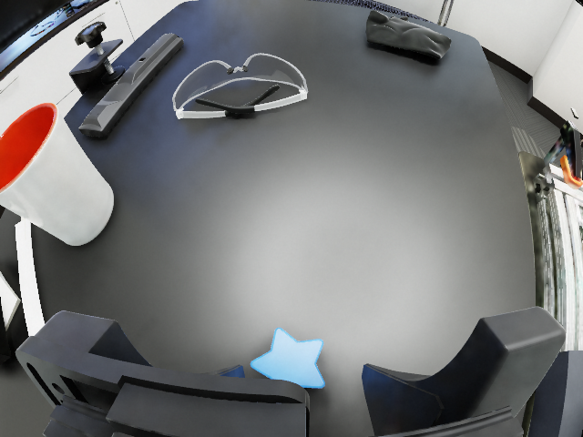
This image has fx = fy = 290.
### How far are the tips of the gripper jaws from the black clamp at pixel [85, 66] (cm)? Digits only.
44.5

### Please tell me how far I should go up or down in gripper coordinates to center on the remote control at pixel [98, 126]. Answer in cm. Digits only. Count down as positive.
-13.3

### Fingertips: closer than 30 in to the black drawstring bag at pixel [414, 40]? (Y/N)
Y

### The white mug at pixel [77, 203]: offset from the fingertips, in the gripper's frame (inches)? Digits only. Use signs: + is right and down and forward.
[-7.1, -2.9, 2.8]

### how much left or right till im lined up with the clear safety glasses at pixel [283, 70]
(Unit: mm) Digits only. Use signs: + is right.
-23

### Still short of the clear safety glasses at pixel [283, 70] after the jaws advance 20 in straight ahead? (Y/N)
N

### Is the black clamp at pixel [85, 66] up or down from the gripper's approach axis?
up

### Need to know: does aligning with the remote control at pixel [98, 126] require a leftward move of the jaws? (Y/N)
Y

